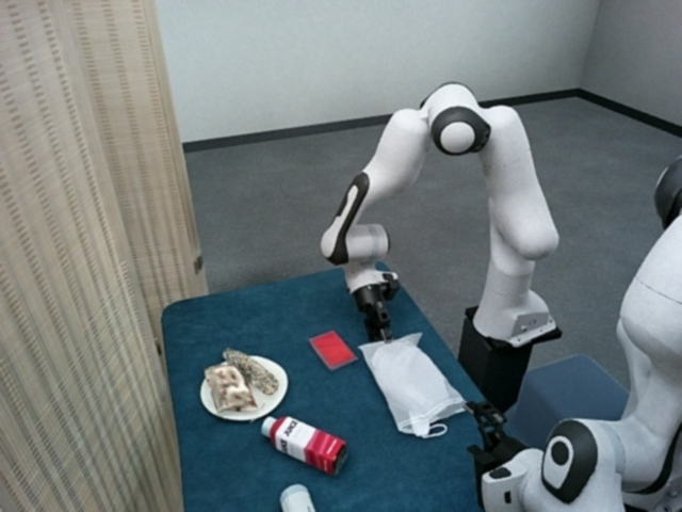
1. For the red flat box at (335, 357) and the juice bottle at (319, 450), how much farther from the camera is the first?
0.29m.
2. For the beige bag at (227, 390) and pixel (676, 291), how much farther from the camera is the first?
0.62m.
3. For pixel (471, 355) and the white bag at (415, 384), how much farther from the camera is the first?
0.30m.
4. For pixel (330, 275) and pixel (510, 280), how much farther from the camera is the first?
0.37m.
